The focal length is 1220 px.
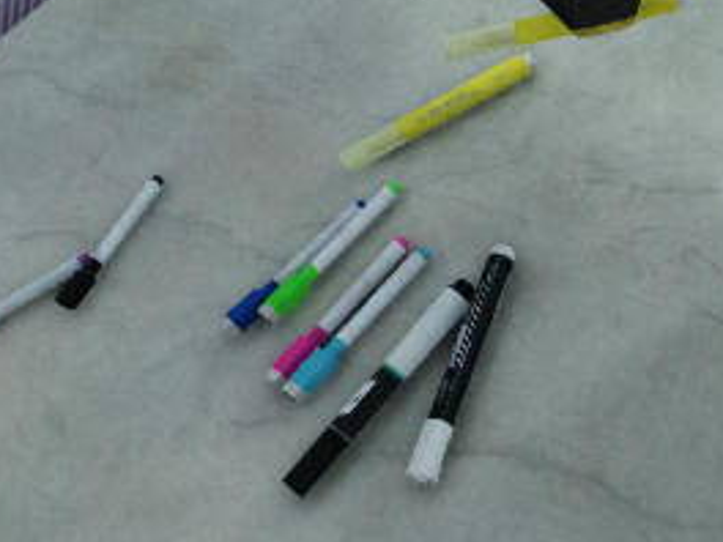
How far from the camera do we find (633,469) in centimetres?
58.9

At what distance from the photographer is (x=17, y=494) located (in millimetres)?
775

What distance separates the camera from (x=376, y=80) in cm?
85.7

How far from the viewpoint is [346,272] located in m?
0.760

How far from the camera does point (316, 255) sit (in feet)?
2.535

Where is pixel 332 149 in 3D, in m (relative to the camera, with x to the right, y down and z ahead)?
(-0.017, -0.081, 0.834)

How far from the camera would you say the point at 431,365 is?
0.687m

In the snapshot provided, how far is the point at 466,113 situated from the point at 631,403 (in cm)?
26.0

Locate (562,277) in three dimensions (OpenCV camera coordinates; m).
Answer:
(0.112, 0.004, 0.680)

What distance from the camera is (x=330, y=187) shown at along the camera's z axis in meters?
0.813

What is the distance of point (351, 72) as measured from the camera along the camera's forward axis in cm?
87.5

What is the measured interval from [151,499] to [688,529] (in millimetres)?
311

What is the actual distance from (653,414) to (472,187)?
0.692 feet
